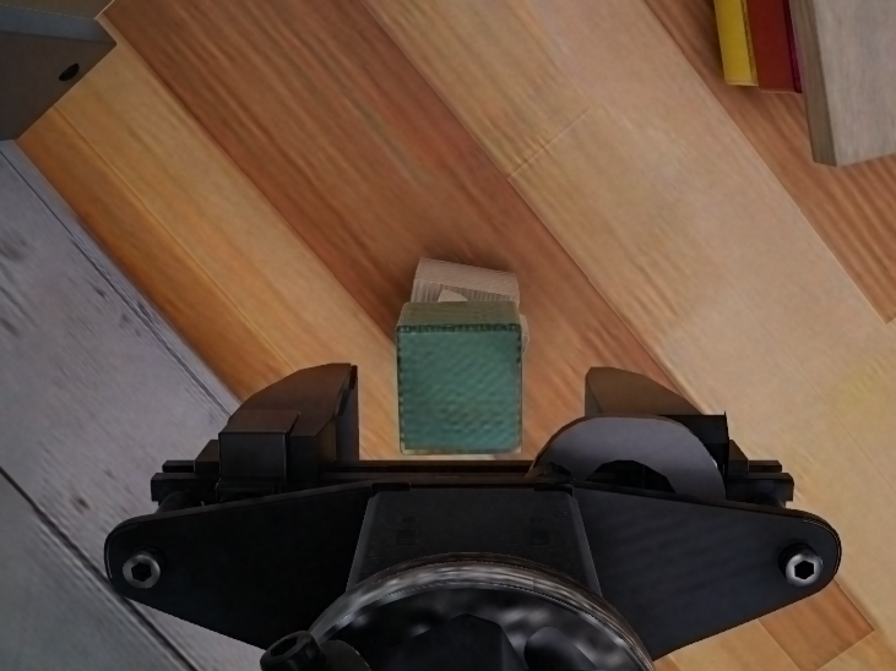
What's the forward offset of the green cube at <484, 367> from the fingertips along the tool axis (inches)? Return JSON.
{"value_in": 1.0}

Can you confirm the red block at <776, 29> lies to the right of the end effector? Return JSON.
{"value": true}

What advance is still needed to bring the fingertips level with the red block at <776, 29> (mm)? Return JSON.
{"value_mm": 56}

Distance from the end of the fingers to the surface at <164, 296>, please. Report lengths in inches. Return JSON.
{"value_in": 5.7}

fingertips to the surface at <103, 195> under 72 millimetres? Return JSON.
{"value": false}

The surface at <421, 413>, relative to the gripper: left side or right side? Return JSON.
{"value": "left"}

